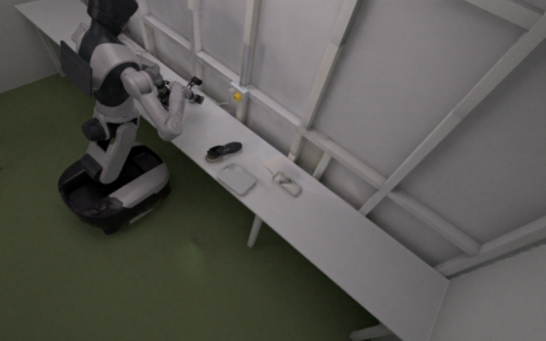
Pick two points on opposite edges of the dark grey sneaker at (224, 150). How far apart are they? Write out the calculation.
Physical size ≈ 27.5 cm
Endpoints: (204, 158), (241, 144)
Size in the image = sqrt((241 - 204)^2 + (158 - 144)^2) = 40 px
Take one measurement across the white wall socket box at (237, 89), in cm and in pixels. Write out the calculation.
Physical size ≈ 16.3 cm
Endpoints: (229, 82), (248, 98)
Size in the image = sqrt((248 - 229)^2 + (98 - 82)^2) = 25 px
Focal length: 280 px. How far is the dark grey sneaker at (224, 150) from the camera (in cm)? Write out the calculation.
Distance from the camera = focal length * physical size / size in the image = 280 * 27.5 / 40 = 192.5 cm
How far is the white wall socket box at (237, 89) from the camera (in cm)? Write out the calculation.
Distance from the camera = focal length * physical size / size in the image = 280 * 16.3 / 25 = 182.6 cm
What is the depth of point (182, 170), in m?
2.671
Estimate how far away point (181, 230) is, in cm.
232.5
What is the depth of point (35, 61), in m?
2.874
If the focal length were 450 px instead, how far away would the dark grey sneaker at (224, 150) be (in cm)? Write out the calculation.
Distance from the camera = focal length * physical size / size in the image = 450 * 27.5 / 40 = 309.4 cm
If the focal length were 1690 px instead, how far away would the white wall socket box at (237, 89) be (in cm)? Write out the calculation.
Distance from the camera = focal length * physical size / size in the image = 1690 * 16.3 / 25 = 1101.9 cm
